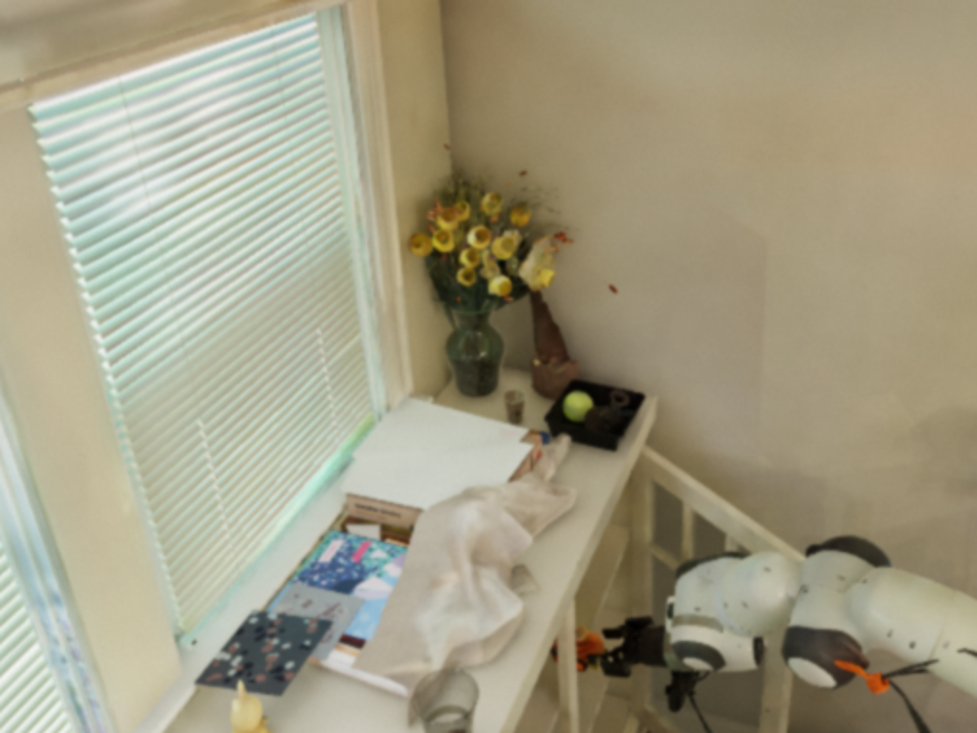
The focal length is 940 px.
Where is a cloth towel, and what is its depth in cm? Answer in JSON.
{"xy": [475, 537], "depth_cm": 155.9}
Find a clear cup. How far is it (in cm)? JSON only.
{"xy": [443, 708], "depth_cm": 132.7}
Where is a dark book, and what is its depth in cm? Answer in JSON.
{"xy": [283, 651], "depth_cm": 138.8}
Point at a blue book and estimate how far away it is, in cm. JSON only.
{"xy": [350, 560], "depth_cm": 156.4}
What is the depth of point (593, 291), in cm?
205.2
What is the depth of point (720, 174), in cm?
184.0
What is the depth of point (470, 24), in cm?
186.7
